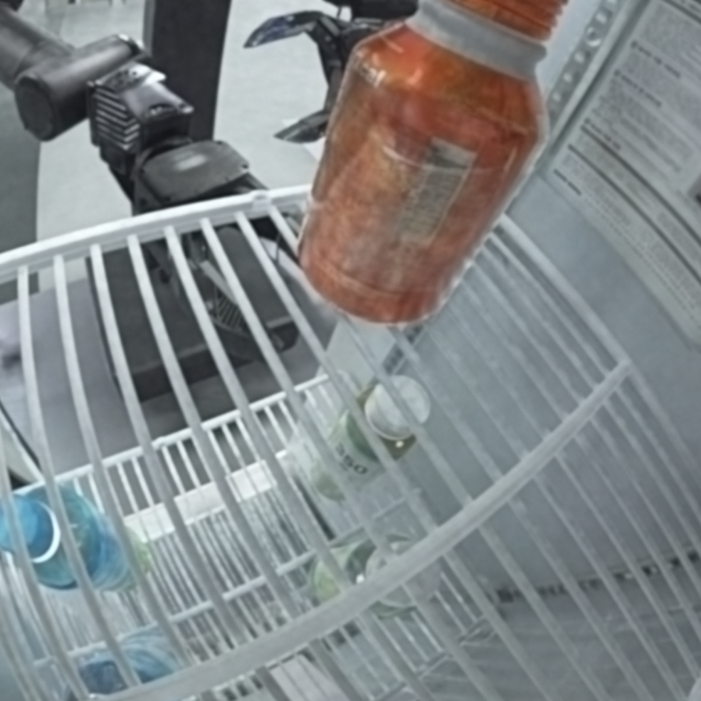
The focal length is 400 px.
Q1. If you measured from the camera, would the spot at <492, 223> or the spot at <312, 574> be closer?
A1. Closer: the spot at <492, 223>

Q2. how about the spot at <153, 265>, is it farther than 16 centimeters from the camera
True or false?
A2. true

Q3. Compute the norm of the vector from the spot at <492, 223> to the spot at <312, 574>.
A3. It comes to 31.8 centimeters.

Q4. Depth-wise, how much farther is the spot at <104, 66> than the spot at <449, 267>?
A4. My estimate is 13.0 centimeters.

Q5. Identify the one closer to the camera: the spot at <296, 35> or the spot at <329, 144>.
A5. The spot at <329, 144> is closest.

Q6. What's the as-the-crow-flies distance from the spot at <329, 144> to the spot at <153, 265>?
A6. Close to 30.6 centimeters.

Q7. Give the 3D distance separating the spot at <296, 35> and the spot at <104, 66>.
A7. About 19.7 centimeters apart.

